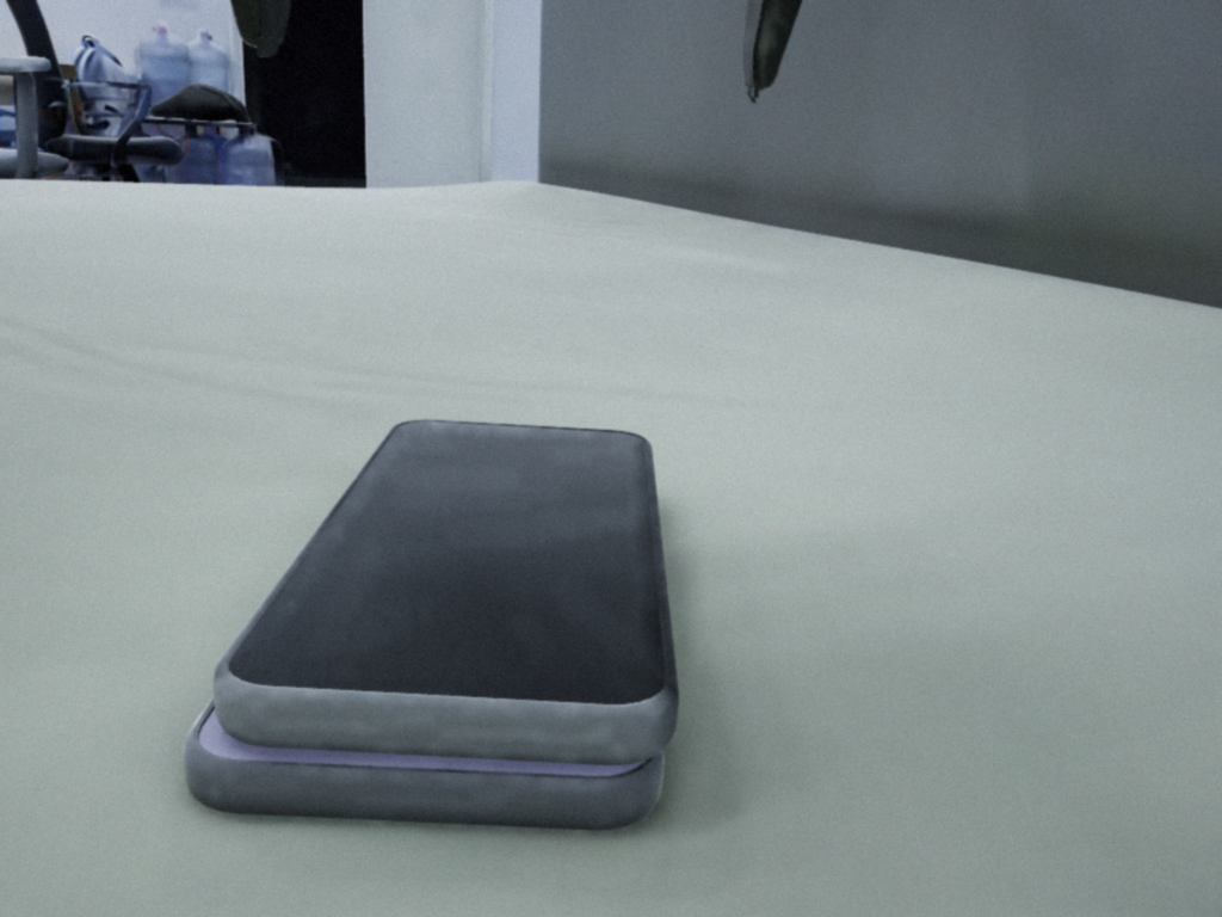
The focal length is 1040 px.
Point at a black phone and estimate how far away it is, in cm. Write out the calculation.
Pixel: (476, 568)
Endpoints: (278, 579), (668, 600)
Span in the image = √((668 − 278)² + (600 − 579)²) = 391 px
True span ≈ 7.4 cm
Distance = focal length × true span / span in the image = 1040 × 7.4 / 391 = 19.7 cm
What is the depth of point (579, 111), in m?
1.425
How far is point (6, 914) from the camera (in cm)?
13.9
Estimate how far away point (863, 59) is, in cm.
93.4
